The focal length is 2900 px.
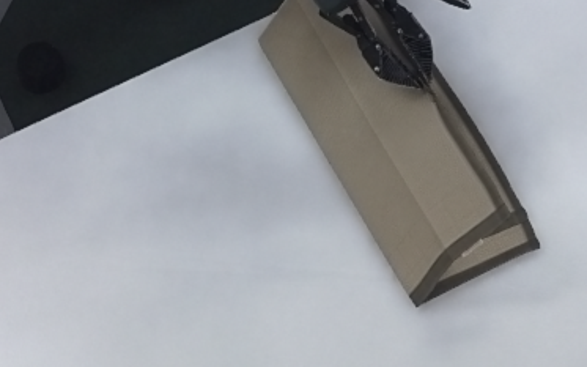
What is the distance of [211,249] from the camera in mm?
3297

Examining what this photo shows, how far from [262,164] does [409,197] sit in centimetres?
20.6

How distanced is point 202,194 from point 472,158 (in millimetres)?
334

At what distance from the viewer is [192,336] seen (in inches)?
127.73

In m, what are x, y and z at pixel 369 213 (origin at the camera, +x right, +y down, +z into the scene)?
(0.086, 0.034, 3.285)

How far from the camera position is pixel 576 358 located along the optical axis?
319.5 centimetres

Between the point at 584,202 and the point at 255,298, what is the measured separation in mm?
390

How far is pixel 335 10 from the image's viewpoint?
320.2 cm

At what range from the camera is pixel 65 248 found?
3312mm

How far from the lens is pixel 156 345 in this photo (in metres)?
3.242

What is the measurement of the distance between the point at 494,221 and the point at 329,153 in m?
0.254

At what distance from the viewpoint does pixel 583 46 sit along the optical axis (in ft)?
11.133

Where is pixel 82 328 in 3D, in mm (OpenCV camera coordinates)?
(-237, 163, 3260)

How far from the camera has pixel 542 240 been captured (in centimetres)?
327.1

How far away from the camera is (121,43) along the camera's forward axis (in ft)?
13.095

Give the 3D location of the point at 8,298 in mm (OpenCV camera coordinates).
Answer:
(-323, 130, 3285)

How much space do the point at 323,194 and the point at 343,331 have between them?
7.00 inches

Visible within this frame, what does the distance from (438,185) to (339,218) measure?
0.480ft
